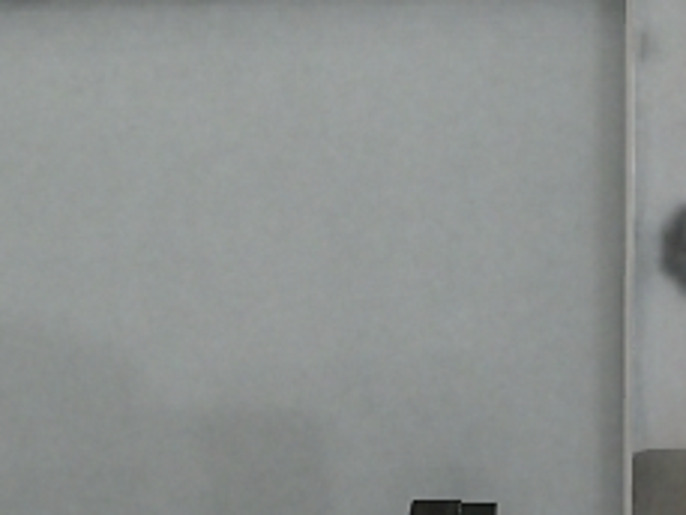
* **estimated depth of the point at column 396, row 465 (cm):** 18
* **the point at column 148, row 40 depth (cm):** 17
* **the point at column 510, row 414 ↔ the point at column 148, row 40 distance (cm):** 8
* **the point at column 582, row 468 depth (from camera) (cm):** 18
* **camera depth of the point at column 130, row 360 (cm):** 18
* **straight-line distance the point at column 130, row 360 to the point at column 594, row 498 (cm):** 7
* **estimated 3D distance, the point at column 582, row 468 to the point at column 396, row 465 (cm):** 3
* **camera-to-point at column 510, row 414 distance (cm):** 18
